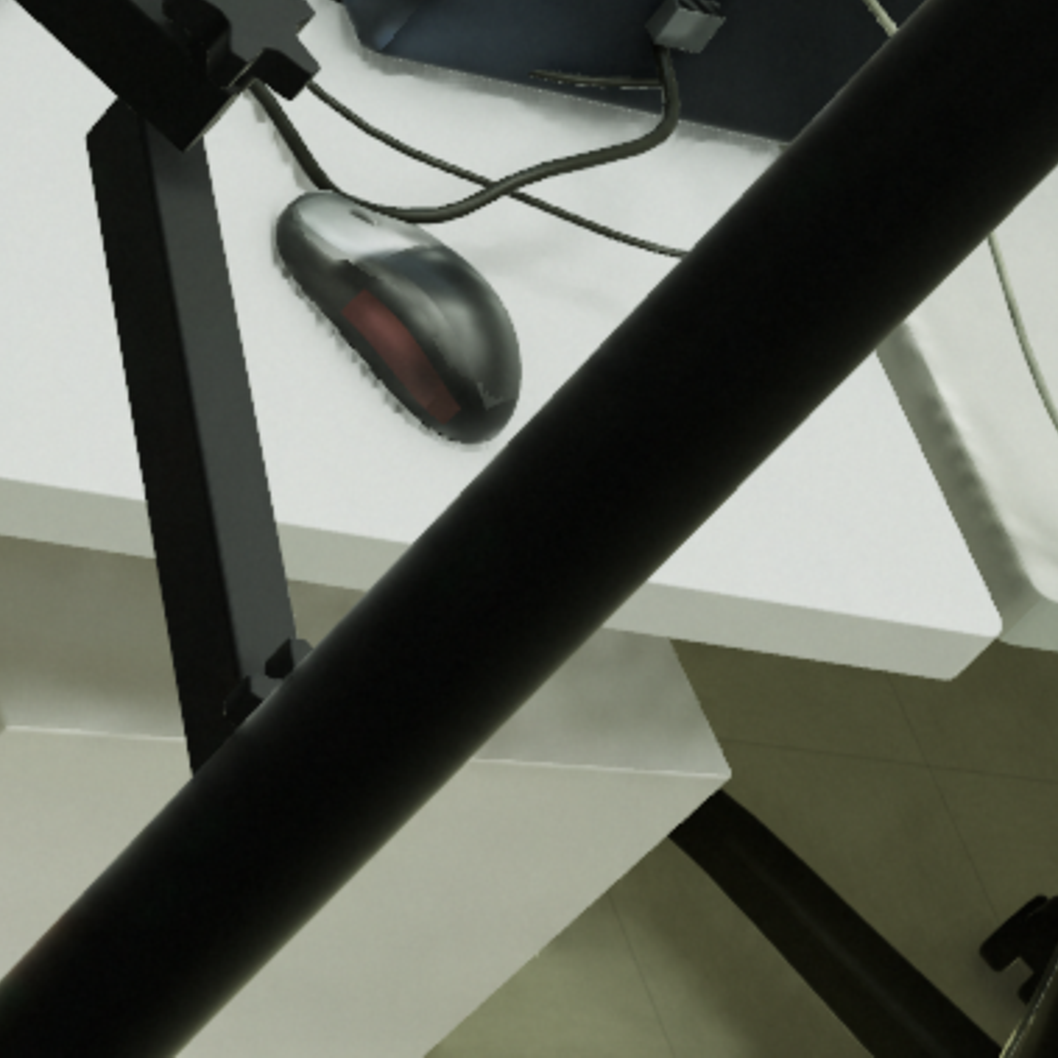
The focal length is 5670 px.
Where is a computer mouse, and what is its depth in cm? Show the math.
Position in the image: (422, 322)
Endpoints: (313, 189), (509, 421)
Apparent size = sqrt((509 - 313)^2 + (421 - 189)^2) = 304 px
True size ≈ 11.6 cm
Depth = focal length * true size / apparent size = 5670 * 11.6 / 304 = 216.4 cm
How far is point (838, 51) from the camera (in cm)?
230.1
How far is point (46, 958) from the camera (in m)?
1.031
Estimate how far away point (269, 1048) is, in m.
2.540
